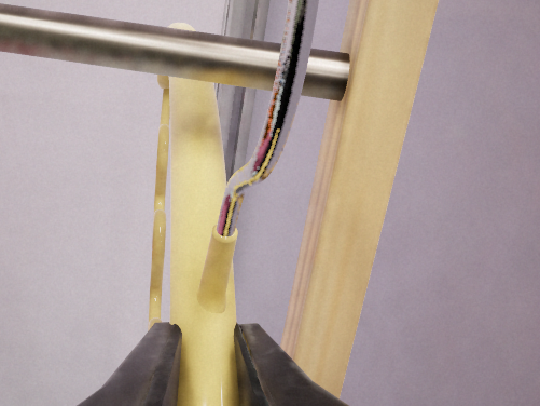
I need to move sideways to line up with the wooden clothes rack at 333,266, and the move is three centimetres right.
